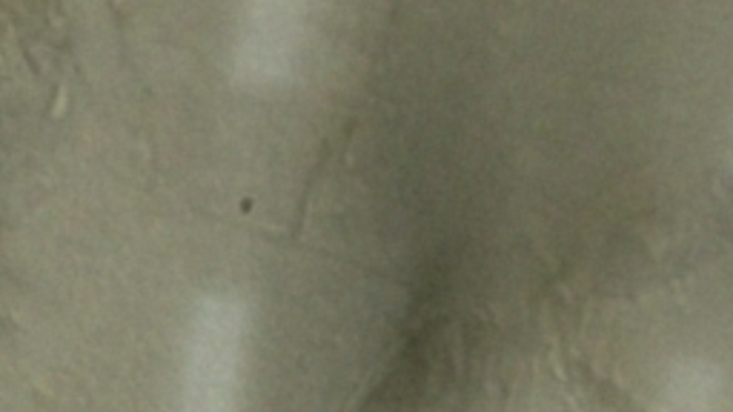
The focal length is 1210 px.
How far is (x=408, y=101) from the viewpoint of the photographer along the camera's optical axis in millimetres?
171

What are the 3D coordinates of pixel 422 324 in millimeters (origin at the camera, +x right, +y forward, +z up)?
(8, 177, -17)

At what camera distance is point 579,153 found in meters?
0.17

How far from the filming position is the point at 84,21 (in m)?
0.17

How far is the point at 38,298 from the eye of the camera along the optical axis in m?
0.18

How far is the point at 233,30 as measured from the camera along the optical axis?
171mm

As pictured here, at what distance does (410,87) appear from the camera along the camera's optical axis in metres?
0.17

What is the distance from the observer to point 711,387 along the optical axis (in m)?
0.17

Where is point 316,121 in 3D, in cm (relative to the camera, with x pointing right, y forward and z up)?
(-0.7, 17.2, 1.2)

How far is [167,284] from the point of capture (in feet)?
0.59

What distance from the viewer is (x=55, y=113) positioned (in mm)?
175
